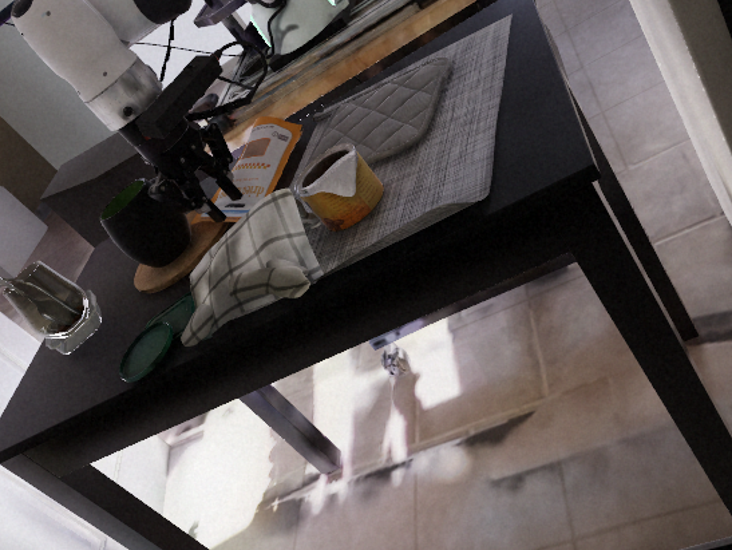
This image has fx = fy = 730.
What is the distance between the camera and the spot at pixel x=375, y=111?
Answer:
~100.2 cm
What's the camera's distance to the clear container at x=82, y=327?
Answer:
~106.1 cm
How far away from the viewer does the spot at pixel x=145, y=192 sit?
Answer:
~101.2 cm
Please verify whether the lens is less than 200 cm from the open orange container at x=347, y=208. Yes or no?
Answer:
yes
